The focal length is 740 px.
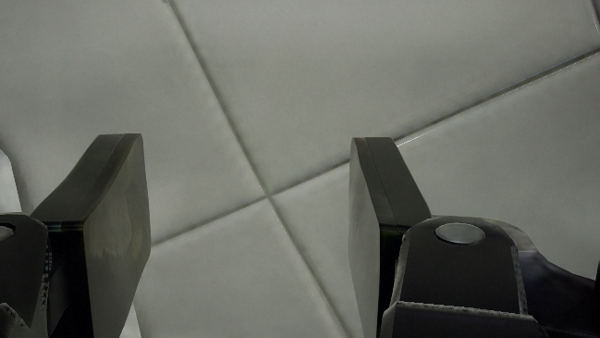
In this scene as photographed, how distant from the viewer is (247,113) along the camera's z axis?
225mm

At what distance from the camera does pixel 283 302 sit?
24.8 cm

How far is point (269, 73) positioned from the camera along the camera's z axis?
221 mm

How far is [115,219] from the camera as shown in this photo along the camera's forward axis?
3.93 inches

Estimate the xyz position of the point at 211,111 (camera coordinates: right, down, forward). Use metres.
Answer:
(-0.027, -0.017, 0.225)

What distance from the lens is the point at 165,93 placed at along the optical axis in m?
0.222

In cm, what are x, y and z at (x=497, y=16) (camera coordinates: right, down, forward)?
(5.7, -4.4, 21.6)

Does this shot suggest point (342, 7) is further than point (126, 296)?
Yes

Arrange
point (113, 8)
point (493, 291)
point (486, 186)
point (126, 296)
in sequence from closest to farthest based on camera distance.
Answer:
point (493, 291), point (126, 296), point (113, 8), point (486, 186)

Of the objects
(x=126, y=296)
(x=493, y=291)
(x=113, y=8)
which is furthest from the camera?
(x=113, y=8)

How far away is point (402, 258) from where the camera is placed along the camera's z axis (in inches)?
2.87

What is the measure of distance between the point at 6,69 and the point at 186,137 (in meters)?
0.057

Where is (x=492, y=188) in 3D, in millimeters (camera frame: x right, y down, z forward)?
(61, 6, 234)

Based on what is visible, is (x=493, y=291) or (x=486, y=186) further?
(x=486, y=186)

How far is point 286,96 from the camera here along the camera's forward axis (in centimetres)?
22.3

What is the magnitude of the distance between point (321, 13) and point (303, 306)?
0.320 ft

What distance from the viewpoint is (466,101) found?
8.86 inches

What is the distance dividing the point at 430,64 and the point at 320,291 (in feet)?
0.273

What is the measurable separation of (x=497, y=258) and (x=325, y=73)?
153 mm

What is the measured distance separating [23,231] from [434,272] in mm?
42

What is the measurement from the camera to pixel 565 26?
21.7cm

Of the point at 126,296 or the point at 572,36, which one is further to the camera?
the point at 572,36

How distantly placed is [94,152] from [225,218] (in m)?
0.131
